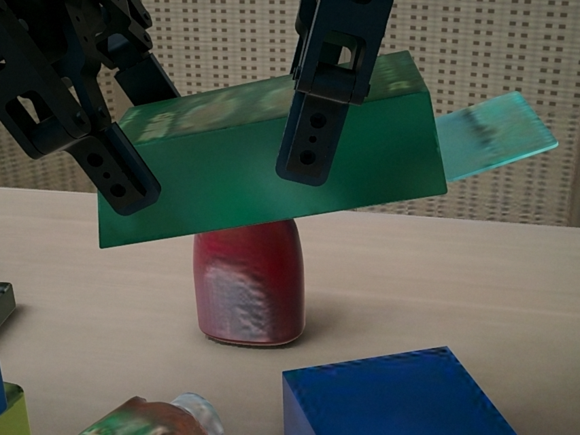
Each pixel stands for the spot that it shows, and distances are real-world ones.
**Question:** Tell me the distance between the point at [282, 7] and the point at [192, 402].
**Answer:** 119.9 cm

**Question:** If I'm looking through this camera, how far away is the point at [282, 7]?
**Answer:** 150.6 cm

**Question:** Need to know if the point at [192, 402] is further from the camera than the point at [172, 151]. Yes or no?
**Answer:** Yes

**Question:** Does the point at [446, 251] fall at a range of less than 40 cm from the camera? Yes or no?
**Answer:** No

**Question:** Tell me which of the point at [215, 174] and the point at [398, 9] is more distant from the lens.
**Answer:** The point at [398, 9]

